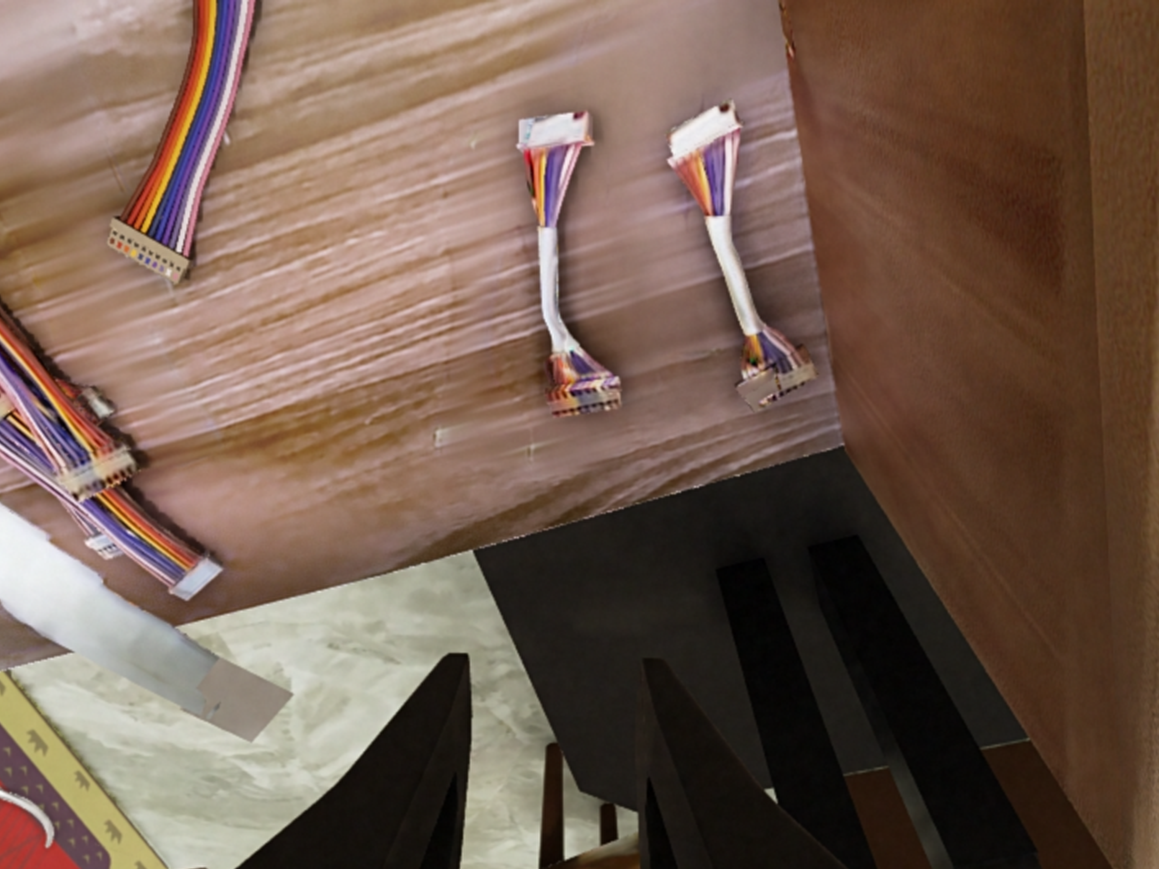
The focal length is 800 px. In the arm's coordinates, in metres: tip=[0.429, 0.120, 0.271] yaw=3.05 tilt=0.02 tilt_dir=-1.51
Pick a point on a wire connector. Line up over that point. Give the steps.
Wire connector: at (762, 354)
Where the gripper would land: (564, 286)
Offset right in the picture ≈ 0.070 m
Offset up in the picture ≈ -0.022 m
Picture right, in the arm's axes = (cos(yaw), sin(yaw)) = (cos(3.05), sin(3.05)) = (-0.996, 0.091)
Picture up, in the arm's axes = (-sin(yaw), cos(yaw)) = (-0.091, -0.996)
Move = offset right · picture right + offset up · picture up = 0.070 · (-0.996, 0.091) + (-0.022) · (-0.091, -0.996) = (-0.068, 0.028) m
Goal = tip + move = (0.429, 0.120) + (-0.068, 0.028) = (0.361, 0.148) m
Distance to move = √((-0.068)² + 0.028²) = 0.074 m
Lined up before the move (within 0.02 m)? 0.074 ≥ 0.02, so no
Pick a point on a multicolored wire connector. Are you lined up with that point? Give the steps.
Multicolored wire connector: at (179, 149)
Where the gripper would land: (564, 286)
Offset right in the picture ≈ -0.125 m
Offset up in the picture ≈ 0.042 m
Picture right, in the arm's axes = (cos(yaw), sin(yaw)) = (cos(3.05), sin(3.05)) = (-0.996, 0.091)
Picture up, in the arm's axes = (-sin(yaw), cos(yaw)) = (-0.091, -0.996)
Move = offset right · picture right + offset up · picture up = -0.125 · (-0.996, 0.091) + 0.042 · (-0.091, -0.996) = (0.121, -0.053) m
Goal = tip + move = (0.429, 0.120) + (0.121, -0.053) = (0.550, 0.067) m
Distance to move = √(0.121² + (-0.053)²) = 0.132 m
Lined up (within 0.02 m)? 0.132 ≥ 0.02, so no
